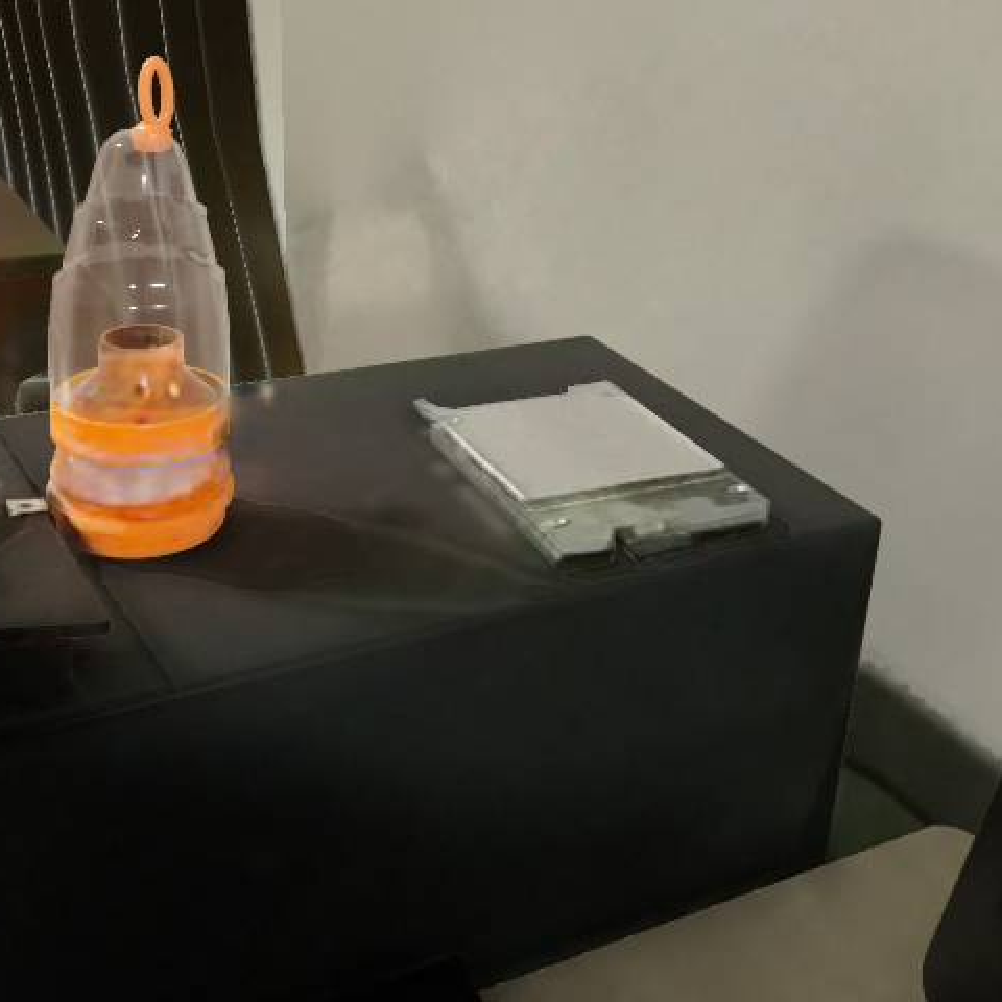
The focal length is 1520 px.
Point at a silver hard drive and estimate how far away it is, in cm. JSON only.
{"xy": [623, 493], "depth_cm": 51.3}
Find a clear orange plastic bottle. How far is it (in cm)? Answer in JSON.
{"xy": [134, 230], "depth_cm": 42.8}
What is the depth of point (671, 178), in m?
0.767
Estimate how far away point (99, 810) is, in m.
0.405
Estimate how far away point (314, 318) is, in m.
1.175
